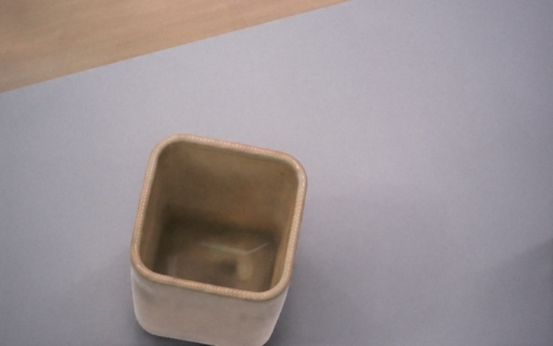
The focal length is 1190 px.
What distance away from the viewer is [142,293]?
23.71 inches

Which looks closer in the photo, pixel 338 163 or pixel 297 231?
pixel 297 231

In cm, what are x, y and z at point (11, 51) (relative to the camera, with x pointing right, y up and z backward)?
(-16.8, 7.7, -75.9)

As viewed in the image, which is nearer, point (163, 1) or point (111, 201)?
point (111, 201)

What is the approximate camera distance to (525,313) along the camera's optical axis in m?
0.699

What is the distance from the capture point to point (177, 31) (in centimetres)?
77.5

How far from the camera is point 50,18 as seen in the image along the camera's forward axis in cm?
77.1

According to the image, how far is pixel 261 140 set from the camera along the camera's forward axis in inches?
28.66

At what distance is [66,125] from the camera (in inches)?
28.36

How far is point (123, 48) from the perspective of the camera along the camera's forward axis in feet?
2.515

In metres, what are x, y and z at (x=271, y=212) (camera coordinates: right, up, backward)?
(-0.003, -0.022, -0.668)

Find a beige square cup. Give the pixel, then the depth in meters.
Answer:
(214, 251), 0.691 meters

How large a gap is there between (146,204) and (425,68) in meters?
0.246

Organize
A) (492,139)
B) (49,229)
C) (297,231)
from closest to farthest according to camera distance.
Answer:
(297,231) → (49,229) → (492,139)

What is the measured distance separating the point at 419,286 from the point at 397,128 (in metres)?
0.102

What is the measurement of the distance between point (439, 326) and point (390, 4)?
0.215 m

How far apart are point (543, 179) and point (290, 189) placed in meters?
0.192

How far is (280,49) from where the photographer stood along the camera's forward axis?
754 millimetres
